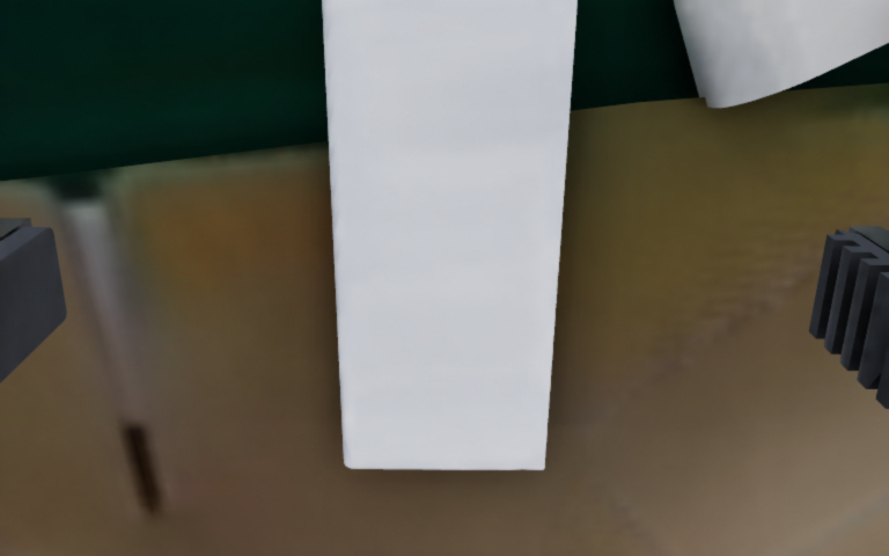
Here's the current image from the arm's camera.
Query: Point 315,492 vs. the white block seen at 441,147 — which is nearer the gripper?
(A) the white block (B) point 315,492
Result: A
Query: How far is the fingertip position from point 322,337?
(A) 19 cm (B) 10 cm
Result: B
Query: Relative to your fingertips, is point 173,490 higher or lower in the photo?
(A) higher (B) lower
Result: B
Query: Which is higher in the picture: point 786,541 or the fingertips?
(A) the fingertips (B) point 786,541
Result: A
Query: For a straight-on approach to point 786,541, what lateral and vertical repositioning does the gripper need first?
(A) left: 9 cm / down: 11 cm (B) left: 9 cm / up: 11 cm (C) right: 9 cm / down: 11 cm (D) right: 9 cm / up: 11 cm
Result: C
